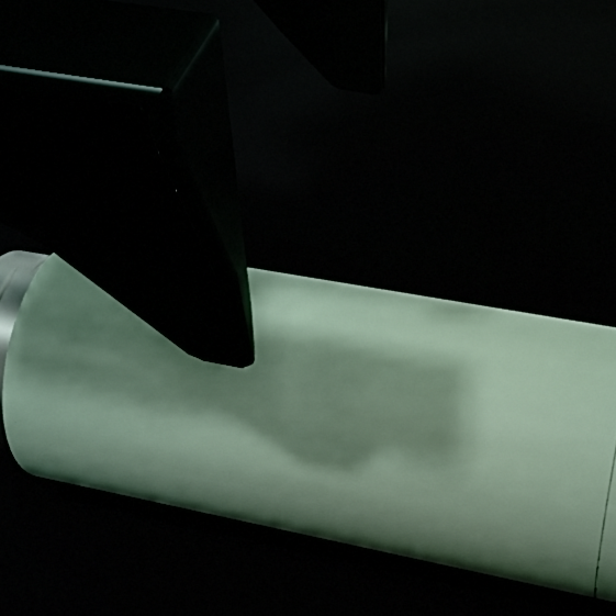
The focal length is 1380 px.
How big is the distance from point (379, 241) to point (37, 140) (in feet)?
0.732

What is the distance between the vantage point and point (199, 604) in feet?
1.059

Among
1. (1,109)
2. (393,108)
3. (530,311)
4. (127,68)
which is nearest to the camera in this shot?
(127,68)

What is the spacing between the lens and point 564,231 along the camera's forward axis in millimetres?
444

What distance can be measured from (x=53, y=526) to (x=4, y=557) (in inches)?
0.57

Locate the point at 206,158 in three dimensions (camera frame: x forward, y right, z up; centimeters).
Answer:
(21.2, -1.5, 2.3)

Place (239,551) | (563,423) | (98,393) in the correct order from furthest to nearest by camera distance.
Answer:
(239,551)
(98,393)
(563,423)

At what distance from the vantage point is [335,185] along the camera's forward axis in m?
0.472

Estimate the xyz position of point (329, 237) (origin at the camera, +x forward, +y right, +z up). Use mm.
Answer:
(445, 7, 23)

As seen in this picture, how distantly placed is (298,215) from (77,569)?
0.536ft

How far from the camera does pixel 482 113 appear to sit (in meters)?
0.509

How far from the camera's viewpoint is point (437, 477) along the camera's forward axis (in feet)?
0.965

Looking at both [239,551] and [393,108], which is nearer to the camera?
[239,551]

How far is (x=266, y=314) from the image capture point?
1.026ft

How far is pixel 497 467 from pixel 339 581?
58 millimetres

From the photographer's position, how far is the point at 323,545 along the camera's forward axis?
33.7 cm

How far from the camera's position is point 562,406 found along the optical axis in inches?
11.38

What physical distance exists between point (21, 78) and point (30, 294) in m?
0.133

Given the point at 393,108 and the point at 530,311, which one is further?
the point at 393,108

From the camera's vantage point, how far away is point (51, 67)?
197mm

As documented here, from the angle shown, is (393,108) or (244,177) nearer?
(244,177)

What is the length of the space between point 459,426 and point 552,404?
0.020 m

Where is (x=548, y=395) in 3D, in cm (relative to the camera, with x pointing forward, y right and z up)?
(29.1, 5.0, -1.8)
